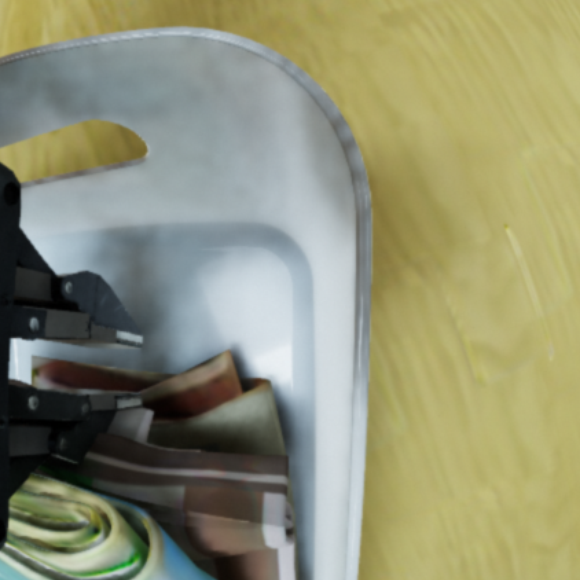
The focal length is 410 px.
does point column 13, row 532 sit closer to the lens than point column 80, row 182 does Yep.
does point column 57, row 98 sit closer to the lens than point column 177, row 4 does Yep.
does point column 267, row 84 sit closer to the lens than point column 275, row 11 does Yep.
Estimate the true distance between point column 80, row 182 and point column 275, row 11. Roughly 13.5 cm.
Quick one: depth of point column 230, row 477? Roughly 11.1 cm.
